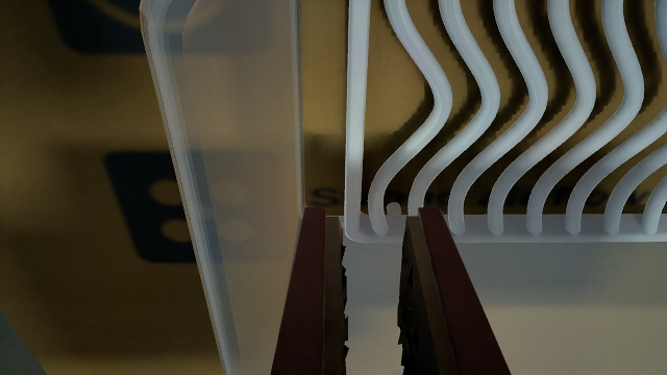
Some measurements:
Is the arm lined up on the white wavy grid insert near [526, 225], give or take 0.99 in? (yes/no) No
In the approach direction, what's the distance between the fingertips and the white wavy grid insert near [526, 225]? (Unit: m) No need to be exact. Around 0.05 m
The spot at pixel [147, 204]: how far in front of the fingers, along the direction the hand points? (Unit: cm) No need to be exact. Around 6 cm
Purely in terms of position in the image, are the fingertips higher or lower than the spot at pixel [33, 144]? Lower
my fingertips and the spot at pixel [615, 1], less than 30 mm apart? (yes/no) No
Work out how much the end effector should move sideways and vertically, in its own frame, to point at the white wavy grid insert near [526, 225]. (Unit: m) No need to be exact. Right: 0.04 m, then down: 0.02 m
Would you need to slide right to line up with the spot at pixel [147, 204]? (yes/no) No
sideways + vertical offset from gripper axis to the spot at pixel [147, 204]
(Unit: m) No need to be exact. Left: 0.06 m, then down: 0.02 m
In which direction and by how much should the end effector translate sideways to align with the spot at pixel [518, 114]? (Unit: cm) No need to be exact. Right: 4 cm
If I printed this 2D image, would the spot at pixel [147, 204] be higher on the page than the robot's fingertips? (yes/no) Yes
